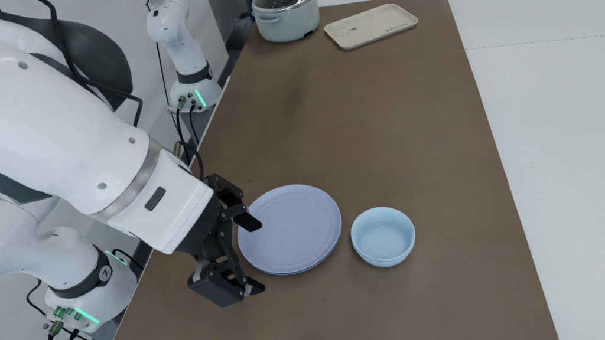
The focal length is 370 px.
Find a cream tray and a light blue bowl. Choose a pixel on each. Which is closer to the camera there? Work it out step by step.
Cream tray: at (371, 25), depth ≈ 137.6 cm
Light blue bowl: at (389, 236), depth ≈ 74.0 cm
Compare the depths: 74.0 < 137.6
Answer: light blue bowl
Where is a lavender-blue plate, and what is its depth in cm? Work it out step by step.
Location: (305, 226)
Edge pixels: (242, 252), (337, 204)
Span in pixels = √((337 - 242)² + (252 - 204)²) = 106 px
Physical span ≈ 22.8 cm
Depth = focal length × physical span / span in pixels = 370 × 22.8 / 106 = 79.6 cm
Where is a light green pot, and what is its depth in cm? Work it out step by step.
Location: (289, 25)
Edge pixels: (257, 23), (319, 19)
Span in pixels = √((319 - 257)² + (23 - 19)²) = 62 px
Physical span ≈ 24.0 cm
Depth = focal length × physical span / span in pixels = 370 × 24.0 / 62 = 143.2 cm
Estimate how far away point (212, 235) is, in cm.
39.8
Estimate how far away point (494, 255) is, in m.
0.686
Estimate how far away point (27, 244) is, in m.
0.659
